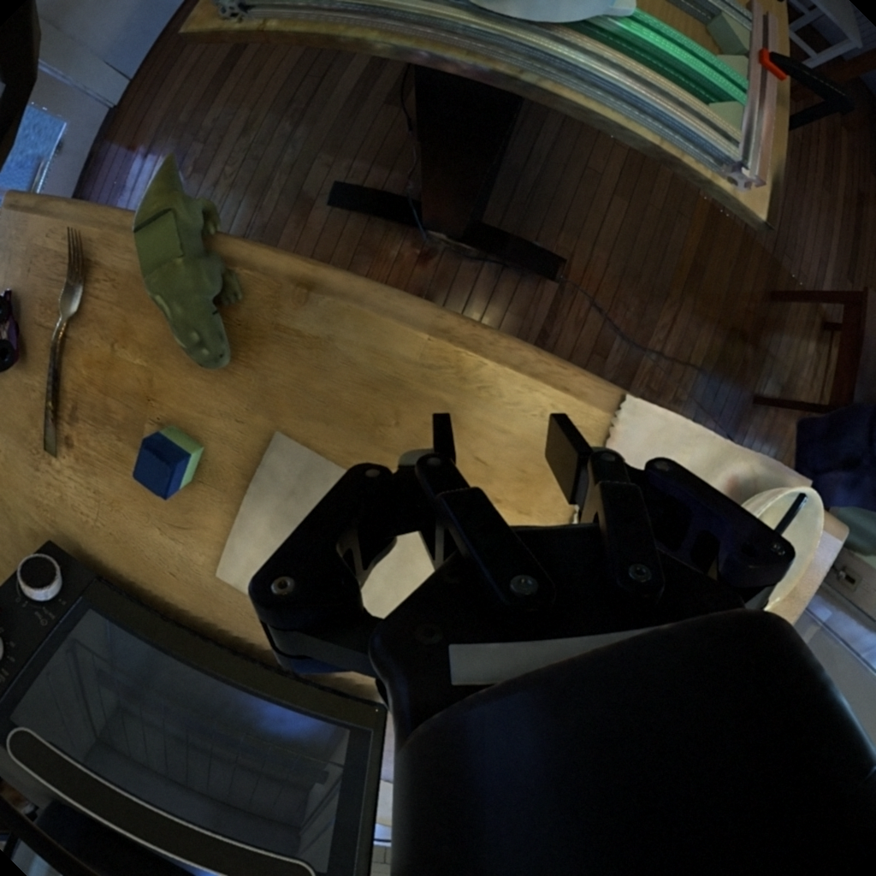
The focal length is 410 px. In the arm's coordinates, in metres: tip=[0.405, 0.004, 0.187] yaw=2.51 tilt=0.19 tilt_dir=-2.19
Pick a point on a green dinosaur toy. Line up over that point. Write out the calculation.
Green dinosaur toy: pixel (163, 227)
Going straight down, the gripper lands at: (471, 395)
Offset right in the picture ≈ -0.179 m
Offset up in the picture ≈ 0.112 m
Picture right, in the arm's axes = (cos(yaw), sin(yaw)) = (cos(2.51), sin(2.51)) = (-0.807, 0.590)
Picture up, in the arm's axes = (-sin(yaw), cos(yaw)) = (-0.590, -0.807)
Move = offset right × picture right + offset up × picture up = -0.179 × (-0.807, 0.590) + 0.112 × (-0.590, -0.807) = (0.078, -0.196) m
Goal = tip + move = (0.405, 0.004) + (0.078, -0.196) = (0.483, -0.192) m
Length of the move = √(0.078² + (-0.196)²) = 0.211 m
Lined up before the move (within 0.02 m)? 0.211 ≥ 0.02, so no
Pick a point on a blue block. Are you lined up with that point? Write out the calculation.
Blue block: pixel (154, 462)
Going straight down, the gripper lands at: (471, 395)
Offset right in the picture ≈ -0.206 m
Offset up in the picture ≈ -0.030 m
Picture right, in the arm's axes = (cos(yaw), sin(yaw)) = (cos(2.51), sin(2.51)) = (-0.807, 0.590)
Picture up, in the arm's axes = (-sin(yaw), cos(yaw)) = (-0.590, -0.807)
Move = offset right × picture right + offset up × picture up = -0.206 × (-0.807, 0.590) + (-0.030) × (-0.590, -0.807) = (0.184, -0.097) m
Goal = tip + move = (0.405, 0.004) + (0.184, -0.097) = (0.589, -0.093) m
Length of the move = √(0.184² + (-0.097)²) = 0.208 m
Lined up (within 0.02 m)? 0.208 ≥ 0.02, so no
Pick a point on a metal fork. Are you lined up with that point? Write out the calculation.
Metal fork: pixel (70, 287)
Going straight down, the gripper lands at: (471, 395)
Offset right in the picture ≈ -0.318 m
Offset up in the picture ≈ 0.101 m
Picture right, in the arm's axes = (cos(yaw), sin(yaw)) = (cos(2.51), sin(2.51)) = (-0.807, 0.590)
Picture up, in the arm's axes = (-sin(yaw), cos(yaw)) = (-0.590, -0.807)
Move = offset right × picture right + offset up × picture up = -0.318 × (-0.807, 0.590) + 0.101 × (-0.590, -0.807) = (0.197, -0.269) m
Goal = tip + move = (0.405, 0.004) + (0.197, -0.269) = (0.602, -0.265) m
Length of the move = √(0.197² + (-0.269)²) = 0.333 m
Lined up (within 0.02 m)? 0.333 ≥ 0.02, so no
